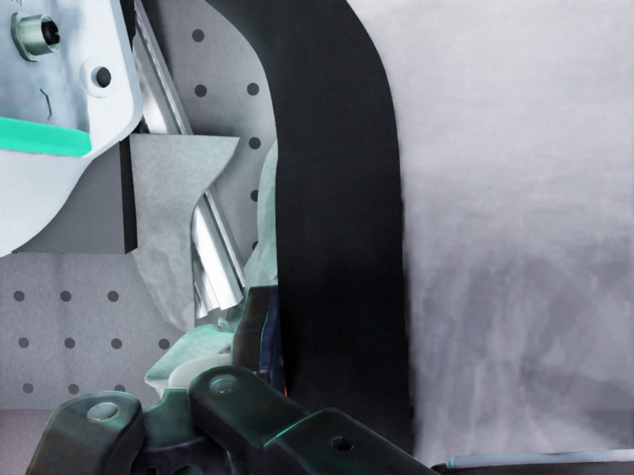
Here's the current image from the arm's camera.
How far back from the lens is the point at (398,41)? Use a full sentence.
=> The camera sees the point at (398,41) at a depth of 137 mm.
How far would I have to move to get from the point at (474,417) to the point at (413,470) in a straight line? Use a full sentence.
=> The 3D distance between the point at (474,417) and the point at (413,470) comes to 48 mm.
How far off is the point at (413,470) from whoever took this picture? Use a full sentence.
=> The estimated depth of the point at (413,470) from the camera is 83 mm.
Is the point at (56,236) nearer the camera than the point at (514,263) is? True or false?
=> False.
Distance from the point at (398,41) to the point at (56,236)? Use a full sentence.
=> The point at (56,236) and the point at (398,41) are 210 mm apart.
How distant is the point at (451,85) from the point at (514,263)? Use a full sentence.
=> The point at (451,85) lies at a distance from the point at (514,263) of about 36 mm.
